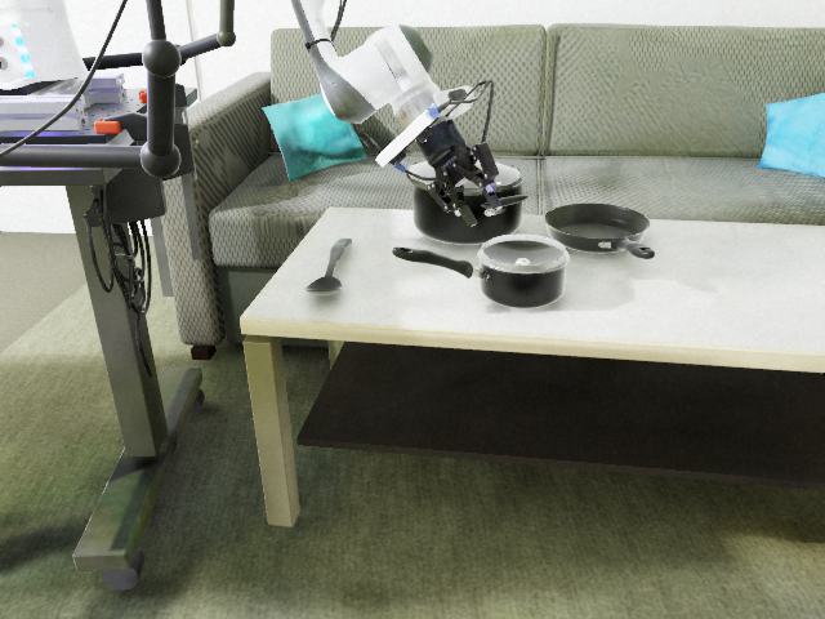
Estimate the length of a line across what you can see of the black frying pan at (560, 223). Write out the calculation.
Physical size ≈ 20.3 cm
Edge pixels: (545, 222), (645, 233)
Size in the image = √((645 − 545)² + (233 − 222)²) = 101 px
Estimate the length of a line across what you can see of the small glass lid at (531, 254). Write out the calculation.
Physical size ≈ 15.1 cm
Edge pixels: (476, 254), (568, 254)
Size in the image = 568 − 476 = 92 px
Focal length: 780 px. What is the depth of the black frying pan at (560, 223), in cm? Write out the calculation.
Depth = focal length × physical size / size in the image = 780 × 20.3 / 101 = 156.8 cm
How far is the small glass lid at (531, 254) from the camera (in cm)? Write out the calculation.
Depth = focal length × physical size / size in the image = 780 × 15.1 / 92 = 128.0 cm
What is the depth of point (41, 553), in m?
1.428
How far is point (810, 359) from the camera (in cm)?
113.6
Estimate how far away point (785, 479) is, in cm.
131.9
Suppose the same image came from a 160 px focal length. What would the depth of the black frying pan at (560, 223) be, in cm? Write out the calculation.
Depth = focal length × physical size / size in the image = 160 × 20.3 / 101 = 32.2 cm
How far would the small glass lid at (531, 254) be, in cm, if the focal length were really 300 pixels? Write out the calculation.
Depth = focal length × physical size / size in the image = 300 × 15.1 / 92 = 49.2 cm
